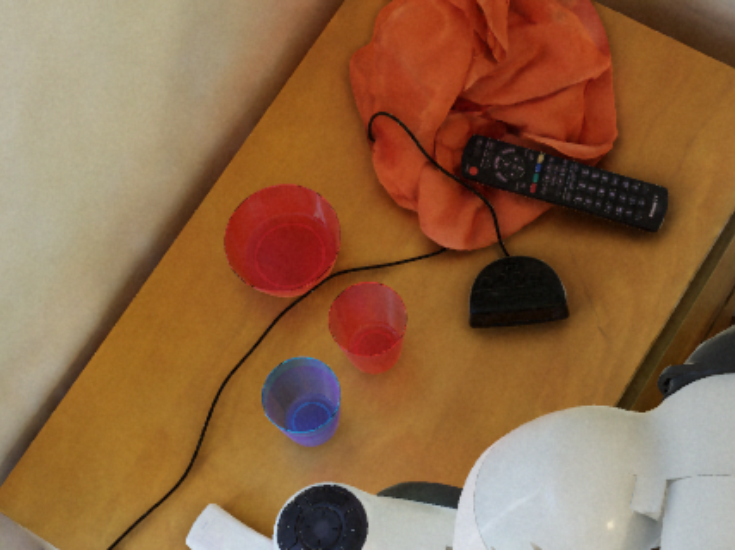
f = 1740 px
Input: If I'm looking through this camera, how far away is the red bowl at (272, 251)? Reply in plain English.
Output: Its depth is about 1.81 m.
Input: The surface at (236, 152) and the surface at (501, 466): which one is nearer to the camera? Reply in plain English.
Output: The surface at (501, 466) is nearer.
Input: From this vantage point, how far off is the surface at (85, 342)? Reply in plain English.
Output: 1.81 m from the camera.
Input: The surface at (524, 483) closer than the black remote control at (546, 171)?
Output: Yes
Input: What's the 3D distance the surface at (12, 323) to the blue cup at (305, 396)? Reply in plain English.
Output: About 0.30 m apart.
